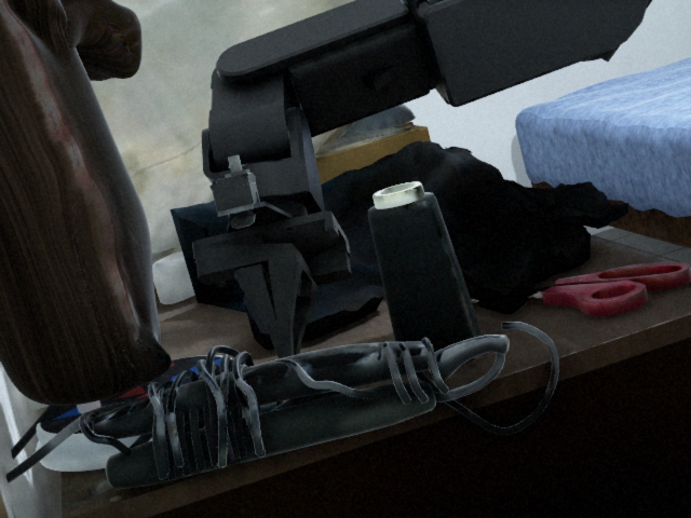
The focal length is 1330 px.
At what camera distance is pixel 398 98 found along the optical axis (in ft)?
3.364

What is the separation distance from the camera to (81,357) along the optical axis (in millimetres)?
807

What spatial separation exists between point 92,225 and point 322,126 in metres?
0.272

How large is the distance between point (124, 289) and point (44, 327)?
0.053 m

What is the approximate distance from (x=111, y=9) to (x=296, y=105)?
18.0cm

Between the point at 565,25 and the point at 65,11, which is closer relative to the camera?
the point at 65,11

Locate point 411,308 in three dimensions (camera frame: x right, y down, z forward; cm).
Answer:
(4.2, 3.1, 84.6)

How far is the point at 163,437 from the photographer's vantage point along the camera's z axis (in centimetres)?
75.9

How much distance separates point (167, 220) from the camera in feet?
4.278

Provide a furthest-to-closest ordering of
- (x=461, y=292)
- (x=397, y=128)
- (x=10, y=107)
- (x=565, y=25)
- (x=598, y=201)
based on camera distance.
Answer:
(x=397, y=128) → (x=598, y=201) → (x=565, y=25) → (x=461, y=292) → (x=10, y=107)

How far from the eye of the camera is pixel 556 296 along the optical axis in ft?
3.046

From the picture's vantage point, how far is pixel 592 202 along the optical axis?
47.40 inches

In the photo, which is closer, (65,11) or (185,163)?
(65,11)

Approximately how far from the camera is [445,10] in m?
0.959

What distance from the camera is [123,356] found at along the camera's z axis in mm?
817

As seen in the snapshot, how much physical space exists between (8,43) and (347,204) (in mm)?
459

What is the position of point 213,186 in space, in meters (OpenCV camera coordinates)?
(-0.086, -0.047, 0.861)
